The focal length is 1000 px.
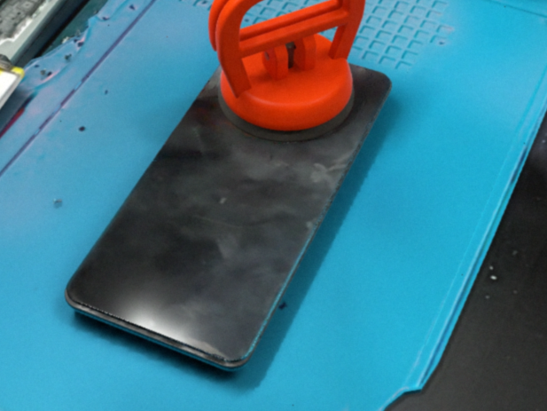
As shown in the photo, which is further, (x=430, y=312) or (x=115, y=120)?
(x=115, y=120)

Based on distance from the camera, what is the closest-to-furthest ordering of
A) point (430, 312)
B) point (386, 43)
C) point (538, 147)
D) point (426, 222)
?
point (430, 312) < point (426, 222) < point (538, 147) < point (386, 43)

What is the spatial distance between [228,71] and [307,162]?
49 millimetres

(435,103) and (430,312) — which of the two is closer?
(430,312)

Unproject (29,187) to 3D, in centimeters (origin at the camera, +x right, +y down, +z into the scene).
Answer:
(-10.2, -0.7, 41.5)

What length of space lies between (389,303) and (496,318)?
4.0 cm

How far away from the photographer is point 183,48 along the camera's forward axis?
18.57 inches

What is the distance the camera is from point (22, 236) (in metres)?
0.398

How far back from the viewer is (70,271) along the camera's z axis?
1.271 feet

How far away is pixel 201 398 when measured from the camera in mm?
353

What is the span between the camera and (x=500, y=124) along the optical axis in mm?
441

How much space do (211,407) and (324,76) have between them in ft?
0.484

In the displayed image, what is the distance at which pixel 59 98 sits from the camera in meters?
0.449

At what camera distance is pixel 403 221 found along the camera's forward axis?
405mm

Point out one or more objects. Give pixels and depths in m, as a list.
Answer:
- black phone [128,328]: 0.359 m
- orange suction cup [266,74]: 0.418 m

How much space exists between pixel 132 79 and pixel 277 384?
172mm

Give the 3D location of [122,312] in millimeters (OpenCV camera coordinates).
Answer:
(-55, 39, 361)

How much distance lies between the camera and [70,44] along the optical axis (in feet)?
1.551
